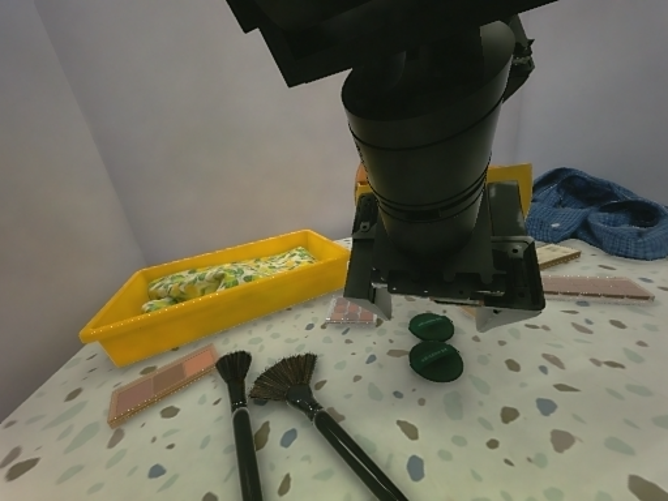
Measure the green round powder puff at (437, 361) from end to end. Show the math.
Actual span ≈ 5.2 cm
Edges: (409, 361), (463, 361)
Span in the image = 463 − 409 = 54 px
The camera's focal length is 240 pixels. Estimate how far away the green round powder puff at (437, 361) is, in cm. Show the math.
Distance = focal length × actual span / span in the image = 240 × 5.2 / 54 = 23.1 cm
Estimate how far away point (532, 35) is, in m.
0.695
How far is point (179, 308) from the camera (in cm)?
30.8
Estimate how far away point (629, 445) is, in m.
0.163
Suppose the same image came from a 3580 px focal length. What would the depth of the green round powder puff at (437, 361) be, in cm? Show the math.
Distance = focal length × actual span / span in the image = 3580 × 5.2 / 54 = 344.7 cm
